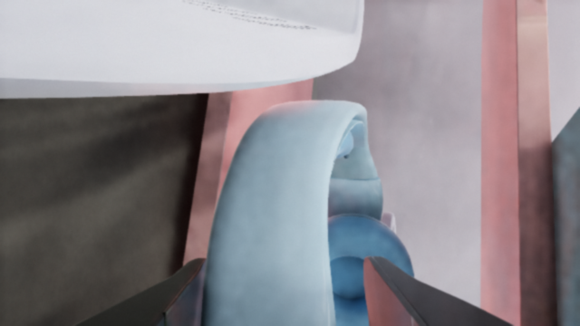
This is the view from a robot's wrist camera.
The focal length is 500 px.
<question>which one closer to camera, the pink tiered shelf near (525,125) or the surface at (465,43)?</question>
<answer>The pink tiered shelf near (525,125).</answer>
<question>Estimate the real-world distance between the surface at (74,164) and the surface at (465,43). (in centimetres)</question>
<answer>Estimated: 47.3 centimetres.</answer>
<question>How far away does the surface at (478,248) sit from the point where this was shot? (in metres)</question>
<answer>The camera is 0.604 metres from the surface at (478,248).</answer>
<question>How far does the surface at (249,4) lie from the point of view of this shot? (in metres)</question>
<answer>Somewhere near 0.233 metres.</answer>
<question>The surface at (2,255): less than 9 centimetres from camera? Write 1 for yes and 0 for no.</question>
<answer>0</answer>
